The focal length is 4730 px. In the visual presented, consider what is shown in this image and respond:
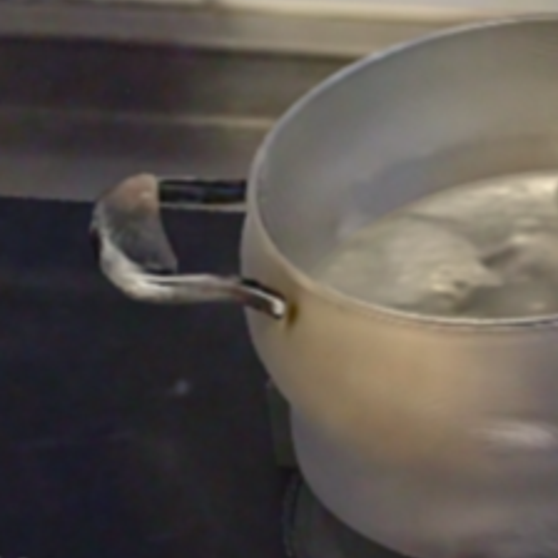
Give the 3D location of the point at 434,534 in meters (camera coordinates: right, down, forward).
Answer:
(0.057, 0.094, 1.731)

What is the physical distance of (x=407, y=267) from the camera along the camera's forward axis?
5.975ft

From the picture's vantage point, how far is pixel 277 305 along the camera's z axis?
1.714 m

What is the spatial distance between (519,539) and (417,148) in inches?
8.00

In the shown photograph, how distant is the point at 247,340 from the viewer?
1948 millimetres

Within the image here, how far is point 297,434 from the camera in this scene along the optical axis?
1.787 meters

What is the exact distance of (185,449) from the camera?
1.890 metres

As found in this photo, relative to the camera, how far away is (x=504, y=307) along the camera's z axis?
1.797 metres

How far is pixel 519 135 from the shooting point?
186.4 centimetres

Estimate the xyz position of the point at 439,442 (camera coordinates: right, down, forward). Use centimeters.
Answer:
(5.7, 5.8, 168.9)

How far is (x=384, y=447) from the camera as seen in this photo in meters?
1.705

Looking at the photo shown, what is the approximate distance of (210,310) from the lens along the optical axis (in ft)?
6.459

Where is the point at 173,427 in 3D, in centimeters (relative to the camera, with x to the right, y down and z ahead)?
(-4.3, 6.0, 190.4)

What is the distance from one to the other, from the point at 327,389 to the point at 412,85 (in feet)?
0.591
